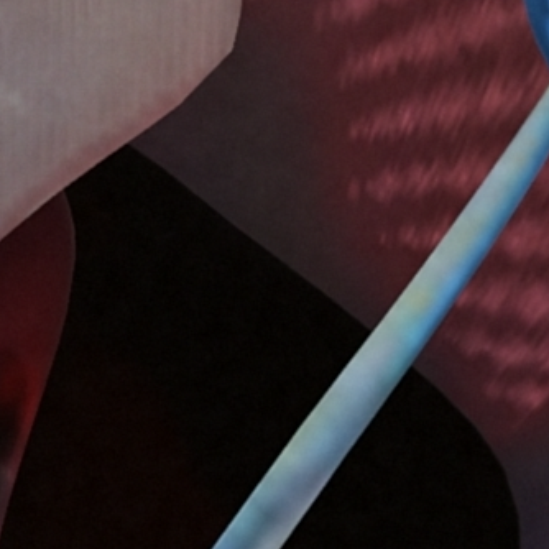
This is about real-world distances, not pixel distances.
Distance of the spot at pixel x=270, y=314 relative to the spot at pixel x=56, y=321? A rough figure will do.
Approx. 6 cm
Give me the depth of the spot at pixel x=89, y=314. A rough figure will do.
Approx. 15 cm
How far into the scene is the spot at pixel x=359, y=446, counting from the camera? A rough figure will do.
Approx. 14 cm
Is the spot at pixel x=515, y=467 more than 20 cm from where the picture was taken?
No
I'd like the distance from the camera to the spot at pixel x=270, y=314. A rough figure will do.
Approx. 16 cm
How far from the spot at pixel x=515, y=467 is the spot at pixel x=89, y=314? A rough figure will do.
Approx. 12 cm
